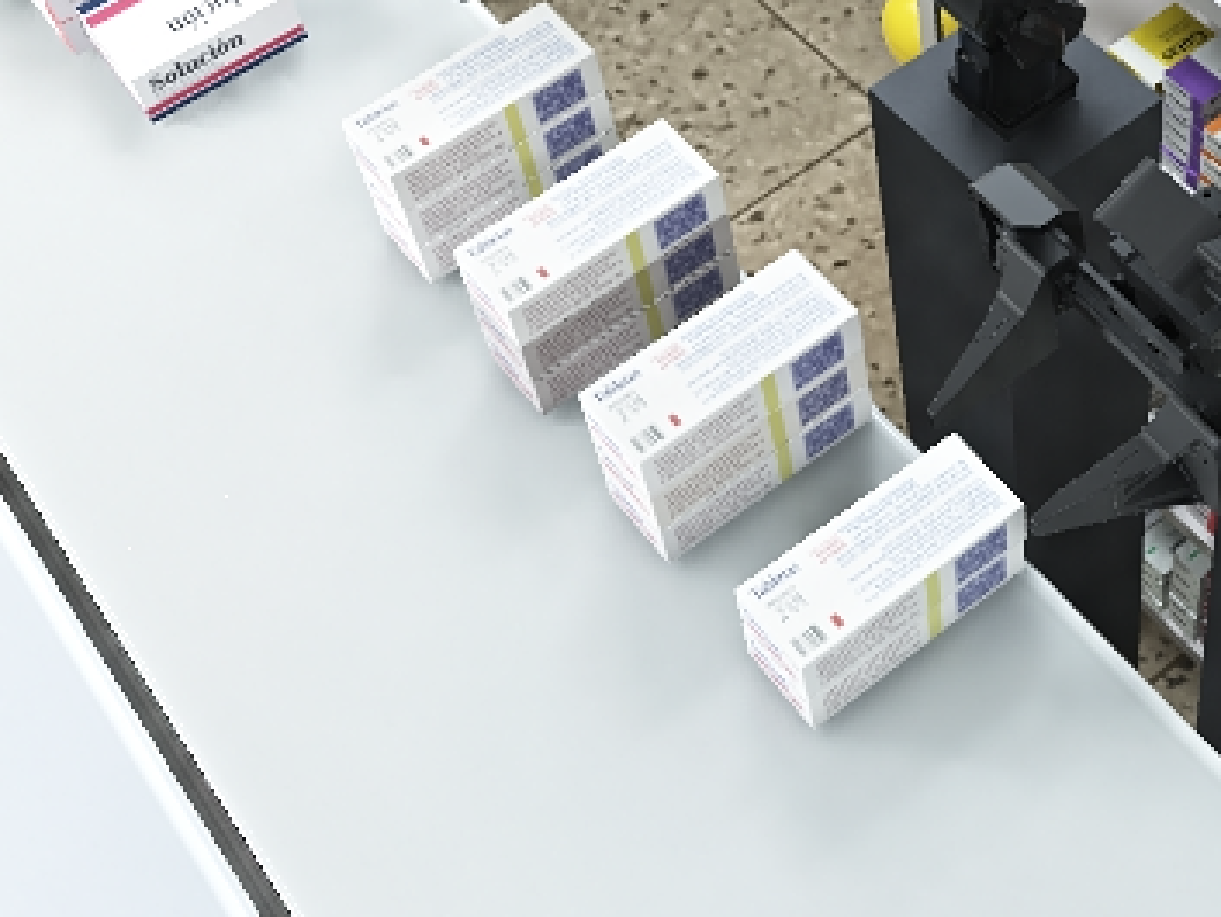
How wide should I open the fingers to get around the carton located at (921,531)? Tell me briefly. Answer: The real width of the carton located at (921,531) is roughly 4.9cm.
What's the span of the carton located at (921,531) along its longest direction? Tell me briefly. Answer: In the real world, the longest dimension of the carton located at (921,531) is about 11.1cm.
